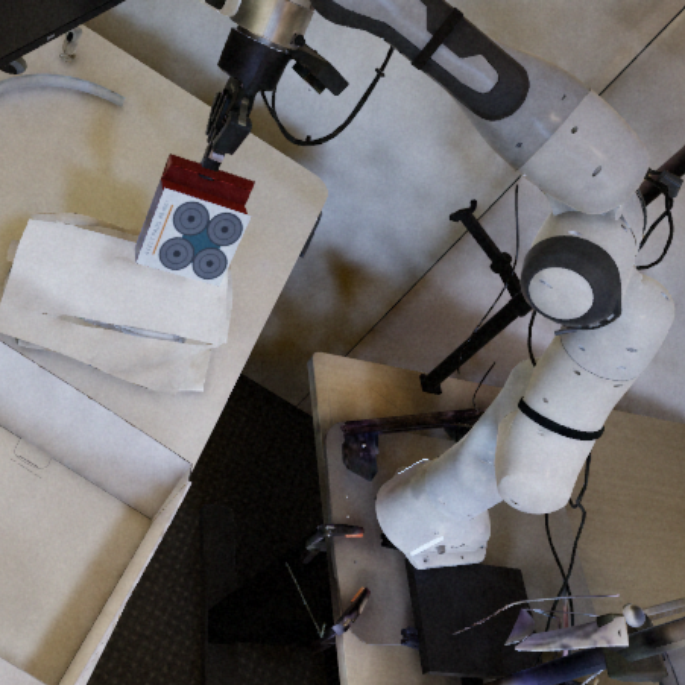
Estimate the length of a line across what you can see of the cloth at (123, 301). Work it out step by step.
True size ≈ 33.4 cm
Opposite edges: (13, 260), (226, 340)
Size in pixels = sqrt((226 - 13)^2 + (340 - 260)^2) = 228 px
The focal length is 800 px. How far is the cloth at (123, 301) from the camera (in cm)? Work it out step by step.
Distance from the camera = focal length * true size / size in pixels = 800 * 33.4 / 228 = 117.2 cm
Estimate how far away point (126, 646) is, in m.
1.950
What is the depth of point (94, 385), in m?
1.202
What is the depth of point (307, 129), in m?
1.848
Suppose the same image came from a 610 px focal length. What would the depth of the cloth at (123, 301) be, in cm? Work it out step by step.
Distance from the camera = focal length * true size / size in pixels = 610 * 33.4 / 228 = 89.4 cm
